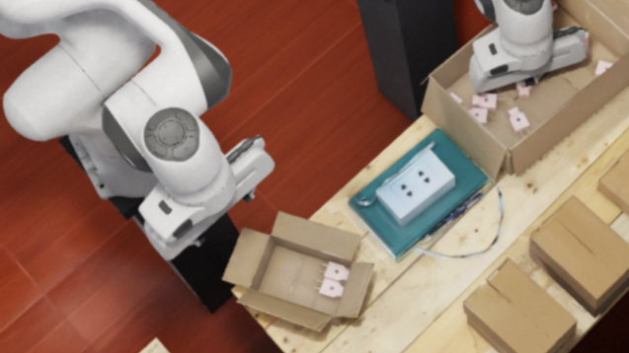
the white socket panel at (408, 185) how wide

My estimate is 8 centimetres.

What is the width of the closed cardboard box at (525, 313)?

Something like 15 centimetres.

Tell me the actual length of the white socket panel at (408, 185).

close to 12 centimetres

